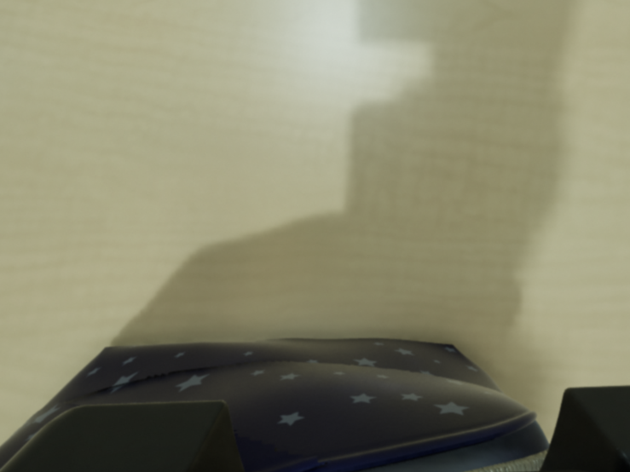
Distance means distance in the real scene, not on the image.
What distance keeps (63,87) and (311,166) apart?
14.6 cm

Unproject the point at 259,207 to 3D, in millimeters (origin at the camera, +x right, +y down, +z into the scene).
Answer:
(-25, -18, 212)

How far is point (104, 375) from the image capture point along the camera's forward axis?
0.601 feet

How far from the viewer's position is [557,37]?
189mm

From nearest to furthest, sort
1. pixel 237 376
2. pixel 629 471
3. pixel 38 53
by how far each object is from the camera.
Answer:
pixel 629 471, pixel 237 376, pixel 38 53

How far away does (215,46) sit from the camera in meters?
0.218

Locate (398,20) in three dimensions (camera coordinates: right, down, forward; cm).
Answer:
(5.1, -12.7, 20.3)

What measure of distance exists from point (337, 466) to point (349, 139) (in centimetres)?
15.7

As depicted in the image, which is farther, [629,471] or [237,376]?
[237,376]

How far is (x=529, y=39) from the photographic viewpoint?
19.1 cm

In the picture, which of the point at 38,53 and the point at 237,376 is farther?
the point at 38,53

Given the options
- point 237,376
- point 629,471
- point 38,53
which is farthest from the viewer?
point 38,53

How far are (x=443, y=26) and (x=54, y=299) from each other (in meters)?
0.255

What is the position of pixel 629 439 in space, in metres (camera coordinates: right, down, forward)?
(0.032, 0.020, 0.037)

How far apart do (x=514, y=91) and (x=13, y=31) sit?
0.944ft

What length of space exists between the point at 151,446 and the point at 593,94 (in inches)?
9.73

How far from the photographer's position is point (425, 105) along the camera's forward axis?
0.655 feet

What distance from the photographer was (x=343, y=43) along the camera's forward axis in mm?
207

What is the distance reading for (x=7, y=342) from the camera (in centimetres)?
22.9

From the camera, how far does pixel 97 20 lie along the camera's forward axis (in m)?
0.228

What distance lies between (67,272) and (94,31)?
0.440ft

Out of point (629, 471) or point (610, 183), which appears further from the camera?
point (610, 183)

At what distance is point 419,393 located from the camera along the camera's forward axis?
0.401 ft
